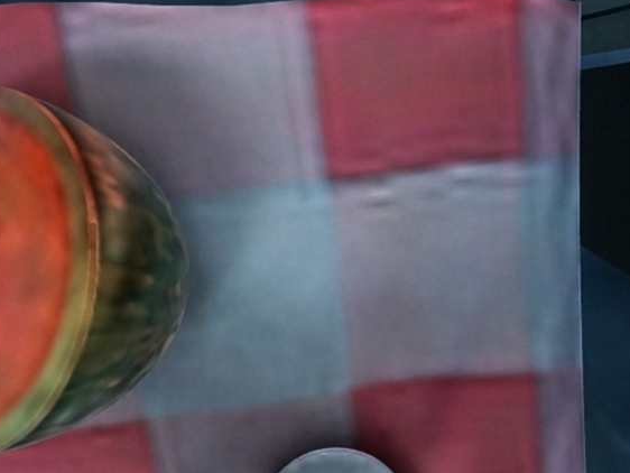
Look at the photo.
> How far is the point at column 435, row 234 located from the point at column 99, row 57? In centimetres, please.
6.8 centimetres
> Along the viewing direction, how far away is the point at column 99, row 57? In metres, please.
0.123 metres
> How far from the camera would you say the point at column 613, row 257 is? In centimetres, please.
46.9 centimetres
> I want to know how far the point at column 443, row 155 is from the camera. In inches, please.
4.8 inches
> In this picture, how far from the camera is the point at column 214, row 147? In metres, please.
0.124 metres
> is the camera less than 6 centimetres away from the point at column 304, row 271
no
